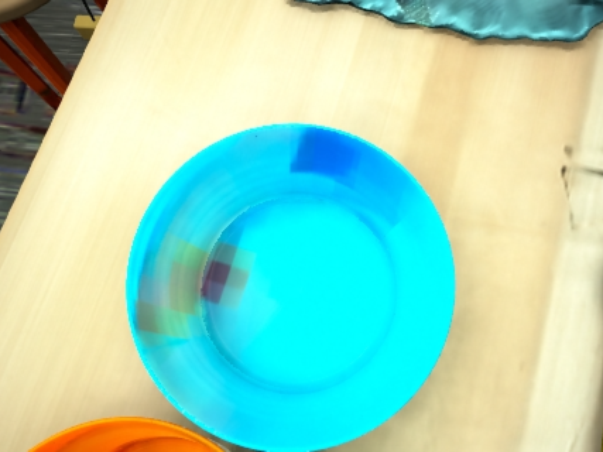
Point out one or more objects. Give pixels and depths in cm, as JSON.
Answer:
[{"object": "blue bowl", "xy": [256, 240], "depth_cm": 21.9}]

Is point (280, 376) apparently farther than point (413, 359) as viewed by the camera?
Yes

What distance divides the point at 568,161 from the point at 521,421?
121 mm

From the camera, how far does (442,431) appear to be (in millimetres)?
198

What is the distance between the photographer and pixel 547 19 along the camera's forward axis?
238mm

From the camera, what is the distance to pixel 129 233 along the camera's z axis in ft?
0.747

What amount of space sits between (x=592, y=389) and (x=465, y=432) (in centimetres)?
5.7

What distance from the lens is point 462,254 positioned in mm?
216

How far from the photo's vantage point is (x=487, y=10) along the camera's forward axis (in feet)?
0.795

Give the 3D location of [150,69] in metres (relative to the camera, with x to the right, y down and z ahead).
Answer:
(-0.082, -0.085, 0.250)

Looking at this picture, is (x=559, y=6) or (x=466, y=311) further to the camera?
(x=559, y=6)

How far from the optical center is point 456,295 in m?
0.212

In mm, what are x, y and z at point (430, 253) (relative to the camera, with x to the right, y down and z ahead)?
(48, 10, 175)

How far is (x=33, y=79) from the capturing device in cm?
103.3

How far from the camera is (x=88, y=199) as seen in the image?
233mm

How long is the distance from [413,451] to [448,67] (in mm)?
184

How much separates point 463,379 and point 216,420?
10.8 cm
